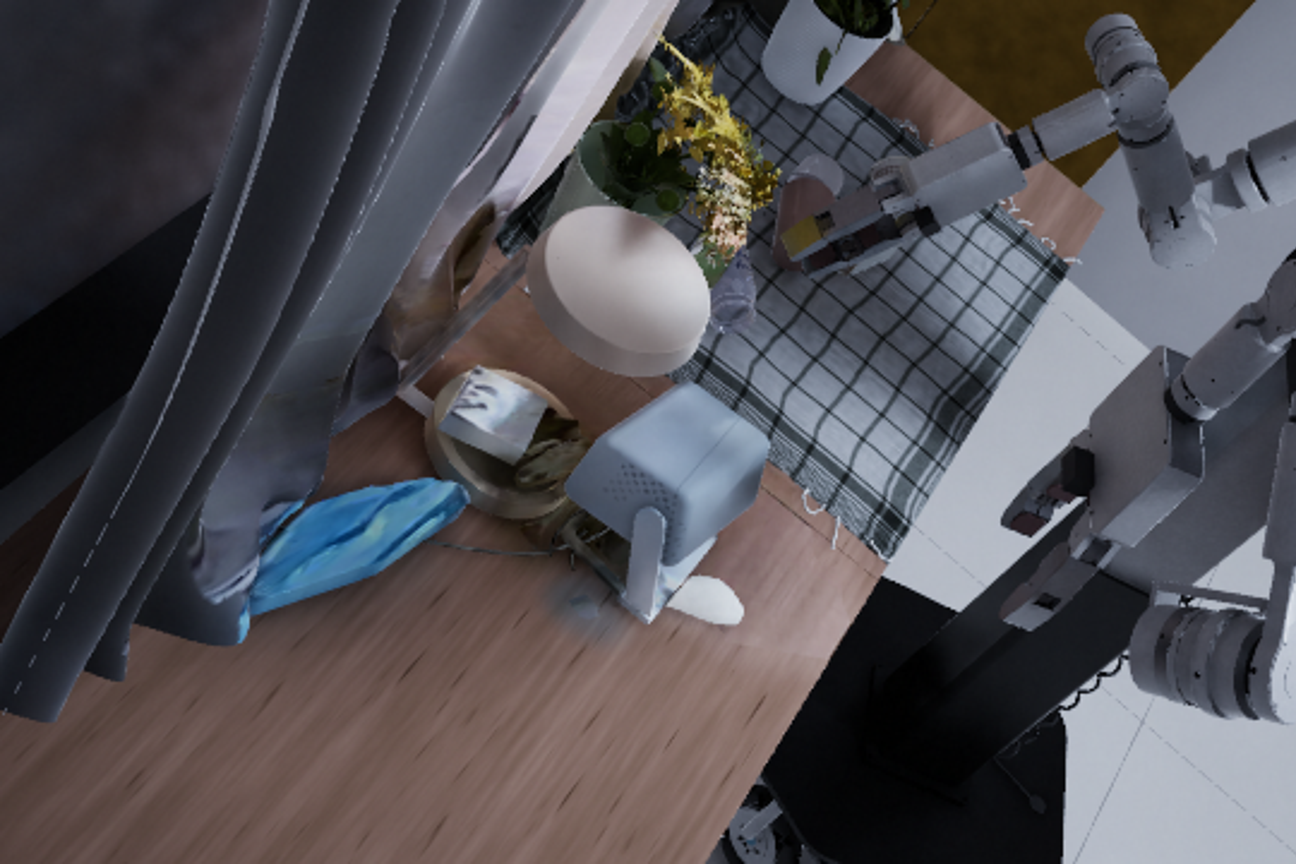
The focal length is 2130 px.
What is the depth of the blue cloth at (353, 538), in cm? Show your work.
Physical span: about 9.0 cm
Edge pixels: (339, 494), (367, 578)
Span in pixels = sqrt((367 - 339)^2 + (578 - 494)^2) = 89 px
Depth = focal length * physical span / span in pixels = 2130 * 9.0 / 89 = 215.4 cm
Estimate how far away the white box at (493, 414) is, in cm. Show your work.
Physical span: about 9.2 cm
Edge pixels: (456, 396), (532, 434)
Span in pixels = sqrt((532 - 456)^2 + (434 - 396)^2) = 85 px
Depth = focal length * physical span / span in pixels = 2130 * 9.2 / 85 = 230.5 cm
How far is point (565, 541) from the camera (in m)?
2.33
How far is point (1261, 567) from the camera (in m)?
4.19
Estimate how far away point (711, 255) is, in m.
2.40
